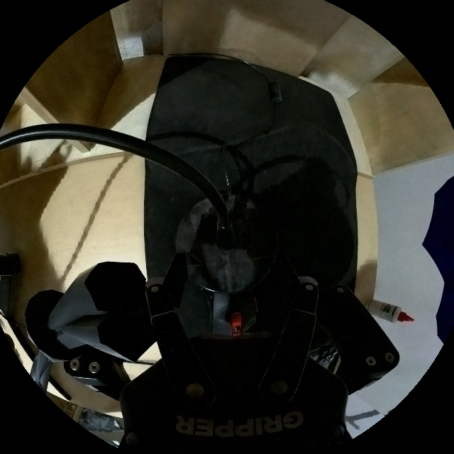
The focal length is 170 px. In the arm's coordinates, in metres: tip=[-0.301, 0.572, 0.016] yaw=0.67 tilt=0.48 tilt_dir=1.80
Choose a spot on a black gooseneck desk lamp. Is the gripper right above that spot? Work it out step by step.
Black gooseneck desk lamp: at (207, 233)
Where the gripper would land: (219, 252)
Gap right in the picture ≈ -0.012 m
Gap up in the picture ≈ 0.020 m
Picture right, in the arm's axes = (cos(yaw), sin(yaw)) = (cos(0.67), sin(0.67)) = (0.784, 0.621)
Picture up, in the arm's axes = (-sin(yaw), cos(yaw)) = (-0.621, 0.784)
Move = gap right × picture right + gap up × picture up = -0.012 × (0.784, 0.621) + 0.020 × (-0.621, 0.784) = (-0.022, 0.008) m
Target = tip + move = (-0.301, 0.572) + (-0.022, 0.008) = (-0.323, 0.580) m
Length of the move = √((-0.022)² + 0.008²) = 0.023 m
Lined up (within 0.02 m)? 0.023 ≥ 0.02, so no
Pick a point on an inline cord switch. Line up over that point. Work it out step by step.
Inline cord switch: at (272, 96)
Where the gripper would land: (219, 252)
Gap right in the picture ≈ 0.096 m
Gap up in the picture ≈ 0.262 m
Picture right, in the arm's axes = (cos(yaw), sin(yaw)) = (cos(0.67), sin(0.67)) = (0.784, 0.621)
Picture up, in the arm's axes = (-sin(yaw), cos(yaw)) = (-0.621, 0.784)
Move = gap right × picture right + gap up × picture up = 0.096 × (0.784, 0.621) + 0.262 × (-0.621, 0.784) = (-0.087, 0.265) m
Target = tip + move = (-0.301, 0.572) + (-0.087, 0.265) = (-0.388, 0.837) m
Length of the move = √((-0.087)² + 0.265²) = 0.279 m
Already lined up (within 0.02 m)? 0.279 ≥ 0.02, so no
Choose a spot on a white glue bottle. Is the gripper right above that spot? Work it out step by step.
White glue bottle: at (391, 312)
Where the gripper would land: (219, 252)
Gap right in the picture ≈ 0.394 m
Gap up in the picture ≈ -0.171 m
Picture right, in the arm's axes = (cos(yaw), sin(yaw)) = (cos(0.67), sin(0.67)) = (0.784, 0.621)
Picture up, in the arm's axes = (-sin(yaw), cos(yaw)) = (-0.621, 0.784)
Move = gap right × picture right + gap up × picture up = 0.394 × (0.784, 0.621) + (-0.171) × (-0.621, 0.784) = (0.415, 0.111) m
Target = tip + move = (-0.301, 0.572) + (0.415, 0.111) = (0.114, 0.683) m
Length of the move = √(0.415² + 0.111²) = 0.430 m
Lined up (within 0.02 m)? 0.430 ≥ 0.02, so no
